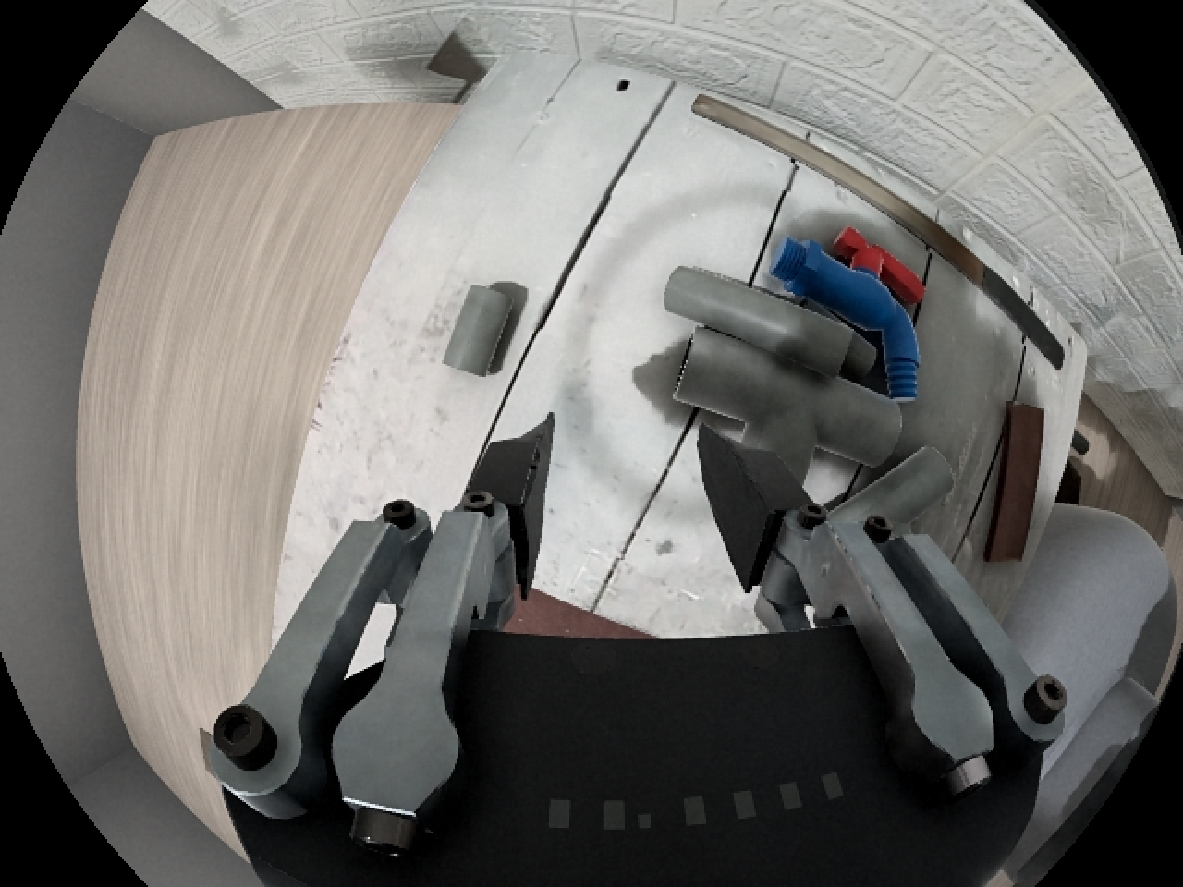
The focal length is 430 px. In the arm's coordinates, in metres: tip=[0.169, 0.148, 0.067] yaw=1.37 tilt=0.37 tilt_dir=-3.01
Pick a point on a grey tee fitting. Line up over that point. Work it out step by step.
Grey tee fitting: at (732, 374)
Where the gripper would land: (630, 423)
Error right in the picture ≈ 0.039 m
Error up in the picture ≈ 0.022 m
Picture right, in the arm's axes = (cos(yaw), sin(yaw)) = (cos(1.37), sin(1.37)) = (0.199, 0.980)
Picture up, in the arm's axes = (-sin(yaw), cos(yaw)) = (-0.980, 0.199)
Move = error right · picture right + error up · picture up = 0.039 · (0.199, 0.980) + 0.022 · (-0.980, 0.199) = (-0.014, 0.043) m
Goal = tip + move = (0.169, 0.148) + (-0.014, 0.043) = (0.155, 0.191) m
Length of the move = √((-0.014)² + 0.043²) = 0.045 m
Lined up already (within 0.02 m)? 0.045 ≥ 0.02, so no
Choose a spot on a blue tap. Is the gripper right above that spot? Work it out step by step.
Blue tap: at (853, 289)
Where the gripper would land: (630, 423)
Error right in the picture ≈ 0.096 m
Error up in the picture ≈ 0.064 m
Picture right, in the arm's axes = (cos(yaw), sin(yaw)) = (cos(1.37), sin(1.37)) = (0.199, 0.980)
Picture up, in the arm's axes = (-sin(yaw), cos(yaw)) = (-0.980, 0.199)
Move = error right · picture right + error up · picture up = 0.096 · (0.199, 0.980) + 0.064 · (-0.980, 0.199) = (-0.044, 0.107) m
Goal = tip + move = (0.169, 0.148) + (-0.044, 0.107) = (0.125, 0.255) m
Length of the move = √((-0.044)² + 0.107²) = 0.116 m
Lined up (within 0.02 m)? 0.116 ≥ 0.02, so no
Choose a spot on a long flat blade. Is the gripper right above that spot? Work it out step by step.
Long flat blade: at (873, 187)
Where the gripper would land: (630, 423)
Error right in the picture ≈ 0.128 m
Error up in the picture ≈ 0.135 m
Picture right, in the arm's axes = (cos(yaw), sin(yaw)) = (cos(1.37), sin(1.37)) = (0.199, 0.980)
Picture up, in the arm's axes = (-sin(yaw), cos(yaw)) = (-0.980, 0.199)
Move = error right · picture right + error up · picture up = 0.128 · (0.199, 0.980) + 0.135 · (-0.980, 0.199) = (-0.107, 0.152) m
Goal = tip + move = (0.169, 0.148) + (-0.107, 0.152) = (0.062, 0.300) m
Length of the move = √((-0.107)² + 0.152²) = 0.186 m
Lined up (within 0.02 m)? 0.186 ≥ 0.02, so no
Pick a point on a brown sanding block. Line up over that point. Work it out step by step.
Brown sanding block: at (1012, 498)
Where the gripper would land: (630, 423)
Error right in the picture ≈ 0.225 m
Error up in the picture ≈ -0.027 m
Picture right, in the arm's axes = (cos(yaw), sin(yaw)) = (cos(1.37), sin(1.37)) = (0.199, 0.980)
Picture up, in the arm's axes = (-sin(yaw), cos(yaw)) = (-0.980, 0.199)
Move = error right · picture right + error up · picture up = 0.225 · (0.199, 0.980) + (-0.027) · (-0.980, 0.199) = (0.071, 0.215) m
Goal = tip + move = (0.169, 0.148) + (0.071, 0.215) = (0.240, 0.363) m
Length of the move = √(0.071² + 0.215²) = 0.226 m
Lined up already (within 0.02 m)? 0.226 ≥ 0.02, so no
